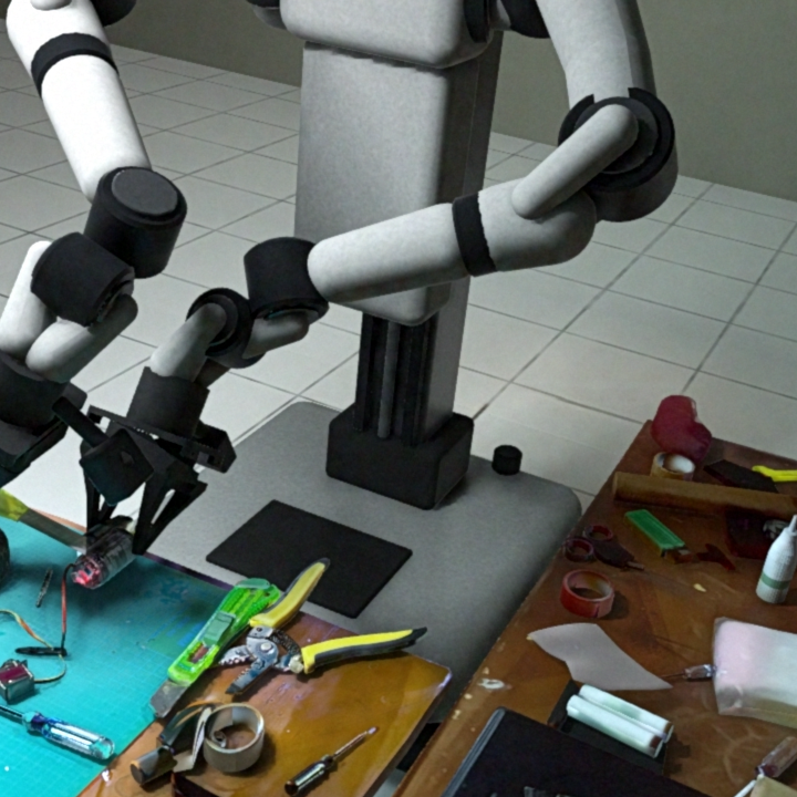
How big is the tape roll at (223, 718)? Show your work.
Real size ≈ 3.9 cm
Edges: (203, 737), (263, 737)
Size in pixels = 263 − 203 = 60 px
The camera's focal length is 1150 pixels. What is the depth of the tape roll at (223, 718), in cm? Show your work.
Depth = focal length × real size ÷ size in pixels = 1150 × 3.9 ÷ 60 = 74.8 cm
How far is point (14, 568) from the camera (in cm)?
92.5
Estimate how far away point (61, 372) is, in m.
0.798
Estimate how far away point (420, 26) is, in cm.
106.4
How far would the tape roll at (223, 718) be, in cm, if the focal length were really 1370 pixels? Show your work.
Depth = focal length × real size ÷ size in pixels = 1370 × 3.9 ÷ 60 = 89.0 cm
